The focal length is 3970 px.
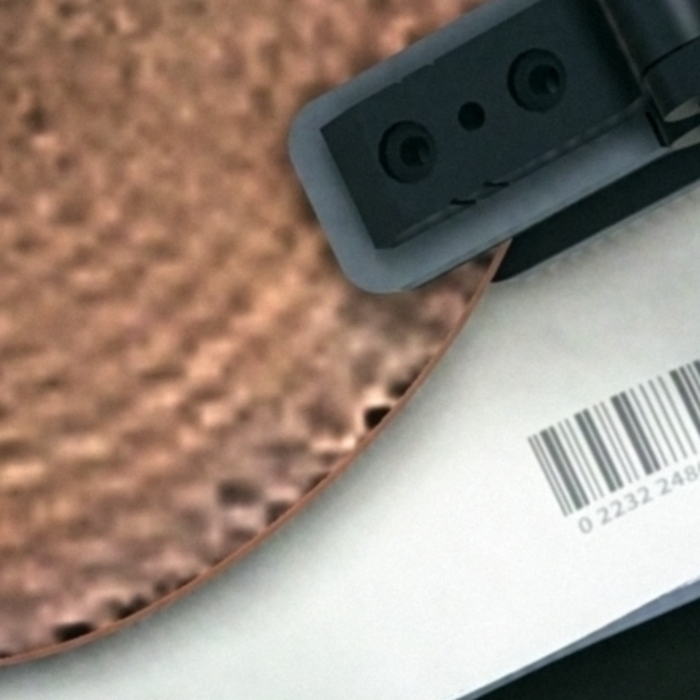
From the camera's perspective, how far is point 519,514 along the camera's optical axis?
17.80 inches

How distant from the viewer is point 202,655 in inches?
17.61

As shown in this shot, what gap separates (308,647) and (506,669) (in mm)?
23

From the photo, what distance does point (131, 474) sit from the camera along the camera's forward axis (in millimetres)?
433

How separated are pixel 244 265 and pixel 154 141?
0.017 m

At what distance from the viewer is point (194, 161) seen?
0.437 meters

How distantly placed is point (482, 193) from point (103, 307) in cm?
5.1

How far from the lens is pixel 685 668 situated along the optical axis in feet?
1.529

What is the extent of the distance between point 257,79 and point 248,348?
0.030 metres

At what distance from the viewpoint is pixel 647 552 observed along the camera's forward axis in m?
0.451

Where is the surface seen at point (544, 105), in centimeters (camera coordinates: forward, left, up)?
(40.2, -2.0, 2.5)

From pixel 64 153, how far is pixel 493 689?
0.079 meters

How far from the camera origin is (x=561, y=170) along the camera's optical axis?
0.407 m

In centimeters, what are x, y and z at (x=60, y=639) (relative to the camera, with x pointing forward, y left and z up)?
(43.3, 3.1, -3.1)

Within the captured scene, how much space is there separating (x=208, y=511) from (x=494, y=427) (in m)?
0.040

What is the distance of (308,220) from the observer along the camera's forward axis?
0.435m

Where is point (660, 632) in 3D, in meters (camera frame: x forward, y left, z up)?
(0.467, -0.037, -0.033)

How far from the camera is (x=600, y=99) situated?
39.7cm
